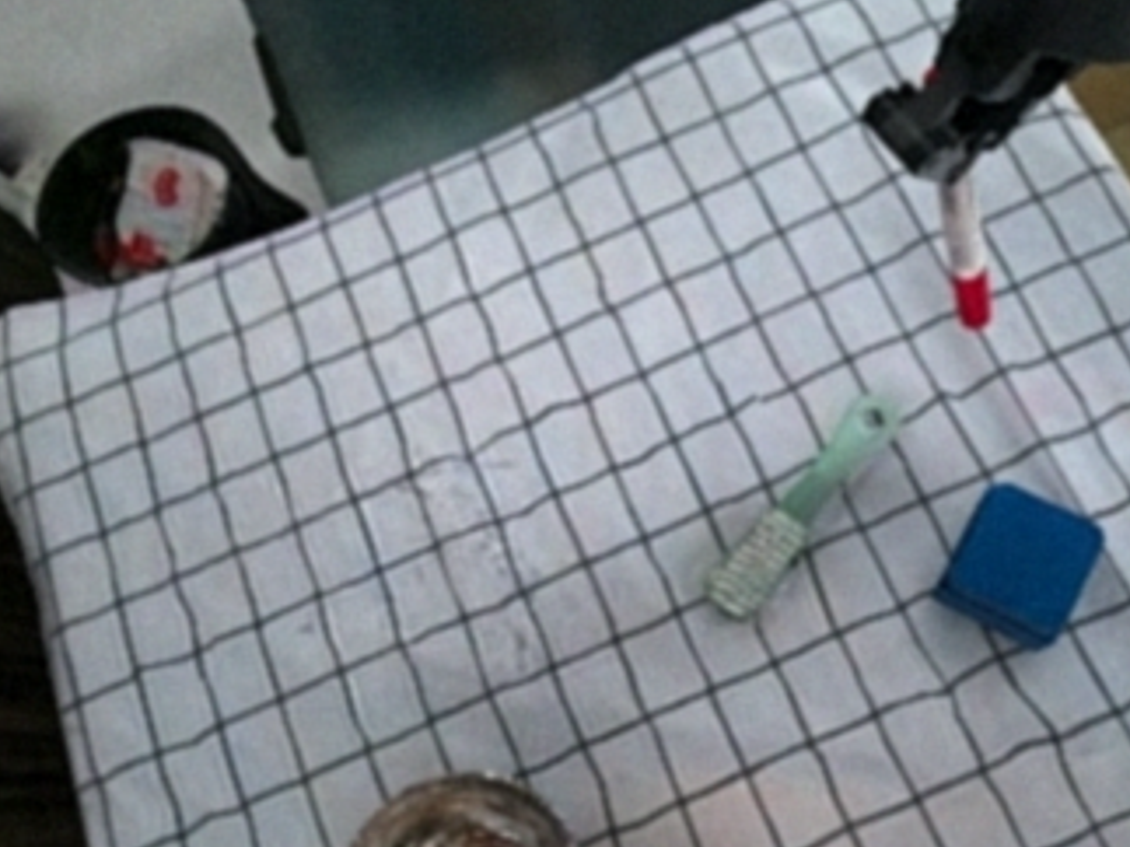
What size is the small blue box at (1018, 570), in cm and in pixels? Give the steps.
True size ~ 7.4 cm
Edge pixels: (990, 628), (1051, 504)
Size in pixels = sqrt((1051 - 990)**2 + (628 - 504)**2) = 138 px
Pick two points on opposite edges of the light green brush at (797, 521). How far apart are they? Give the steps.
True size ~ 15.7 cm
Edge pixels: (720, 613), (895, 407)
Size in pixels = sqrt((895 - 720)**2 + (613 - 407)**2) = 270 px
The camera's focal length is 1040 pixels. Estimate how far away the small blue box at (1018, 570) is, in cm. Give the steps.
Distance = focal length * true size / size in pixels = 1040 * 7.4 / 138 = 55.8 cm
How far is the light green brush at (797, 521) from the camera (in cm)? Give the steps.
Distance = focal length * true size / size in pixels = 1040 * 15.7 / 270 = 60.5 cm
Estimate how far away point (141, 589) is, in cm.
63.0
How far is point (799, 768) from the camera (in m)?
0.557
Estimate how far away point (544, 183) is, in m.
0.682
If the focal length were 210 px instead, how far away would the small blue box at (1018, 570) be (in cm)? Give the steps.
Distance = focal length * true size / size in pixels = 210 * 7.4 / 138 = 11.3 cm
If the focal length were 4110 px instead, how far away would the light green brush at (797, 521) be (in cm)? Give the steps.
Distance = focal length * true size / size in pixels = 4110 * 15.7 / 270 = 239.0 cm
